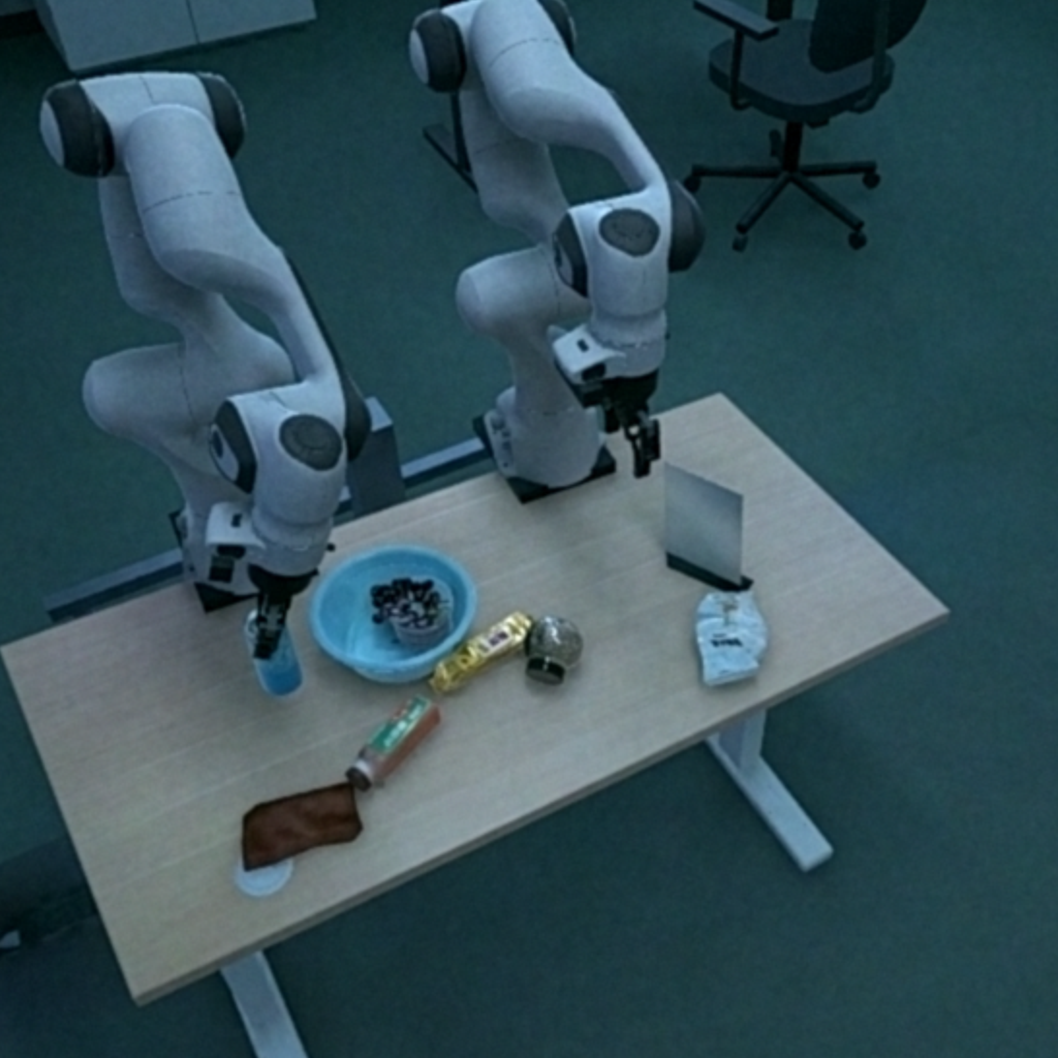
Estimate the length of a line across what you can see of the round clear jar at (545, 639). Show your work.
Physical size ≈ 8.2 cm
Edge pixels: (525, 634), (582, 648)
Size in the image = √((582 − 525)² + (648 − 634)²) = 59 px
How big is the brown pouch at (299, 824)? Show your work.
Physical size ≈ 14.4 cm
Edge pixels: (240, 841), (356, 809)
Size in the image = √((356 − 240)² + (841 − 809)²) = 120 px
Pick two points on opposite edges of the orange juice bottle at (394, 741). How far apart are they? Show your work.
Physical size ≈ 12.5 cm
Edge pixels: (366, 771), (433, 703)
Size in the image = √((433 − 366)² + (771 − 703)²) = 95 px
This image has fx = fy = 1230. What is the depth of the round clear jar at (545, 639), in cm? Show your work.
Distance from the camera = focal length × physical size / size in the image = 1230 × 8.2 / 59 = 170.9 cm
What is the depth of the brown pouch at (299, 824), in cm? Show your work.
Distance from the camera = focal length × physical size / size in the image = 1230 × 14.4 / 120 = 147.6 cm
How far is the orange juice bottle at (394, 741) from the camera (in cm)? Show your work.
Distance from the camera = focal length × physical size / size in the image = 1230 × 12.5 / 95 = 161.8 cm
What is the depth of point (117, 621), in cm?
178.2
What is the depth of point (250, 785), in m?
1.60
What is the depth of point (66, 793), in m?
1.59
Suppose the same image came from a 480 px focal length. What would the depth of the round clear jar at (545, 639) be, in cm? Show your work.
Distance from the camera = focal length × physical size / size in the image = 480 × 8.2 / 59 = 66.7 cm
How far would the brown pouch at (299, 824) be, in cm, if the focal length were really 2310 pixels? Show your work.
Distance from the camera = focal length × physical size / size in the image = 2310 × 14.4 / 120 = 277.2 cm
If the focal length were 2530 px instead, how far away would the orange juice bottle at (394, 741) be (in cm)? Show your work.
Distance from the camera = focal length × physical size / size in the image = 2530 × 12.5 / 95 = 332.9 cm
